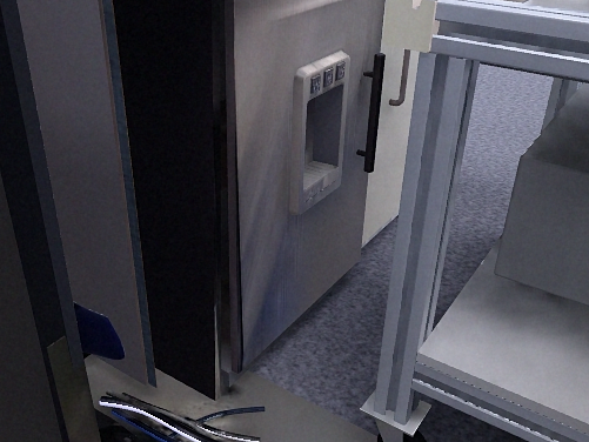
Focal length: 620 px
what depth is the surface at (x=588, y=185) at
[cm] Tell me briefly.

About 62.4cm.

Which is farther from the spot the photo was taken from, the surface at (x=365, y=315) or the fridge at (x=289, y=60)? Answer in a sentence.

That would be the surface at (x=365, y=315).

Determine the distance from the fridge at (x=289, y=60) to the surface at (x=495, y=223). [cm] Tell me briefly.

Best guess: 68.2cm.

